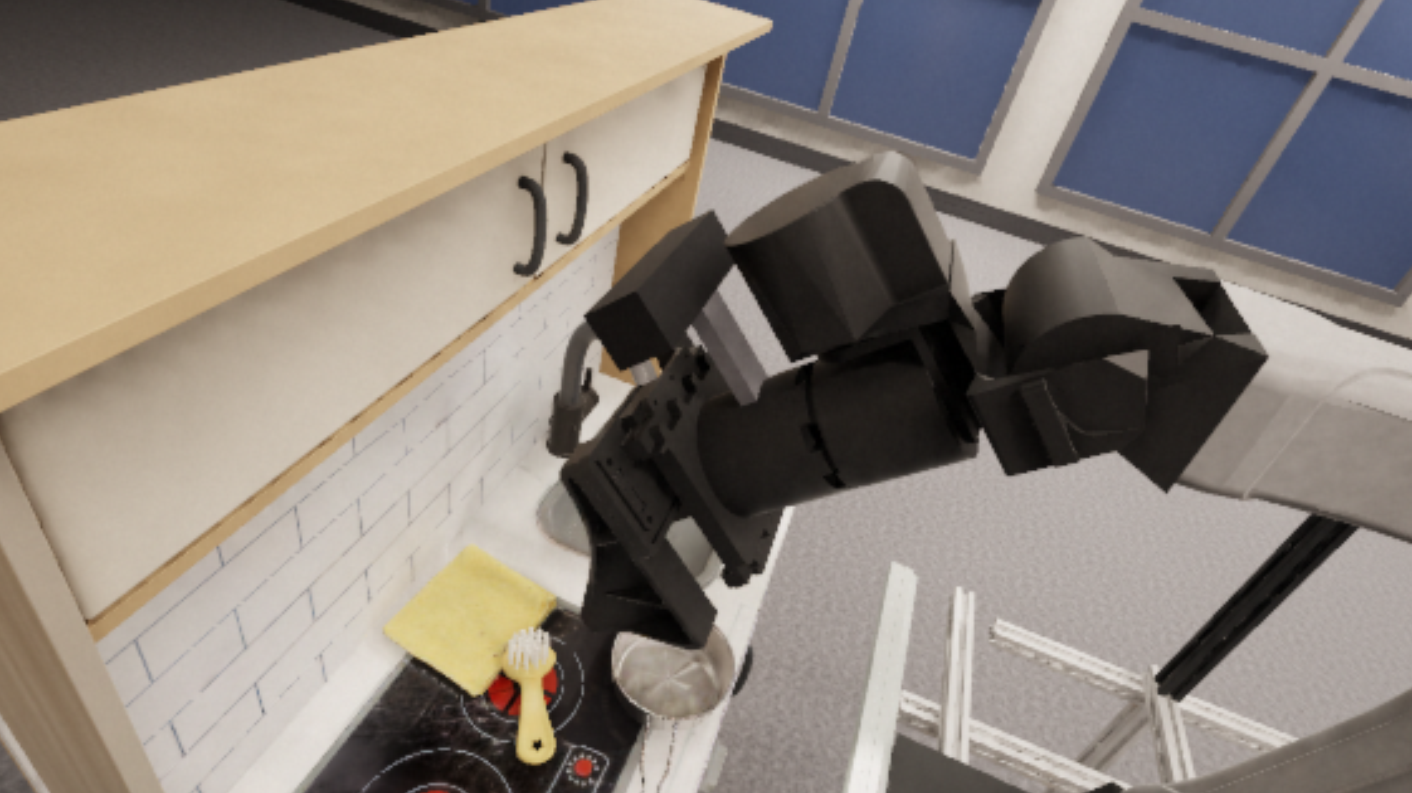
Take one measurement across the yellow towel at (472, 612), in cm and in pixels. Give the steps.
Real size: about 9.9 cm
Opposite edges: (430, 664), (510, 568)
Apparent size = sqrt((510 - 430)^2 + (664 - 568)^2) = 125 px
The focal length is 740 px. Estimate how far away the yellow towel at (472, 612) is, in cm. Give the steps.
Depth = focal length * real size / apparent size = 740 * 9.9 / 125 = 58.6 cm
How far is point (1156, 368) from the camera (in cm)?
23.1
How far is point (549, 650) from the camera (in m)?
0.580
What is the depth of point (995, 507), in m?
1.859
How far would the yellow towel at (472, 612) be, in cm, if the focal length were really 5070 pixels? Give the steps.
Depth = focal length * real size / apparent size = 5070 * 9.9 / 125 = 401.5 cm
